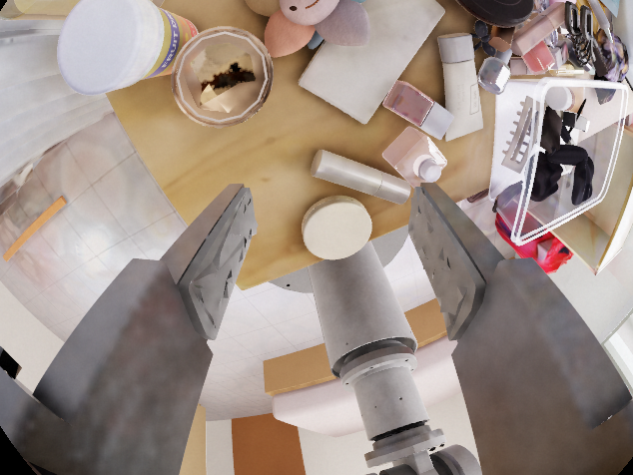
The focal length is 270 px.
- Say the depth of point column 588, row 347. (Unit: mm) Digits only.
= 17
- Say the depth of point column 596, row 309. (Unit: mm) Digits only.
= 838
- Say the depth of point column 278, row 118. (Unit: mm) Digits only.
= 211
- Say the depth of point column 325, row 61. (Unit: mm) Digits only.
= 178
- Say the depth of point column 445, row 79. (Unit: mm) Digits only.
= 193
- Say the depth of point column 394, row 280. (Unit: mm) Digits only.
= 1487
